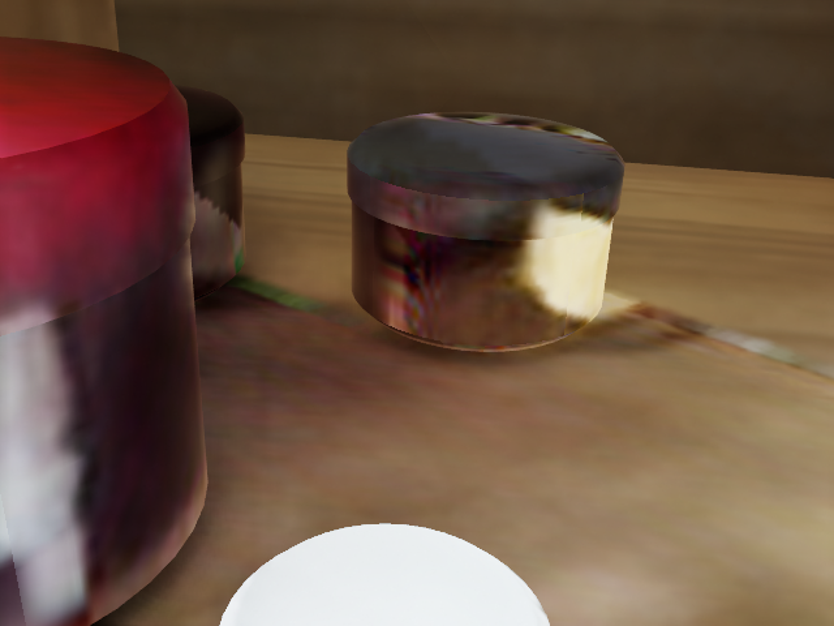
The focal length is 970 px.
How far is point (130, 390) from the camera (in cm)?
11.8
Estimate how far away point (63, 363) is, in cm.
10.8
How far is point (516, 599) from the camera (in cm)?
8.8
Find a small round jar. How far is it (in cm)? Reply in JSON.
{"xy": [498, 200], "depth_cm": 18.2}
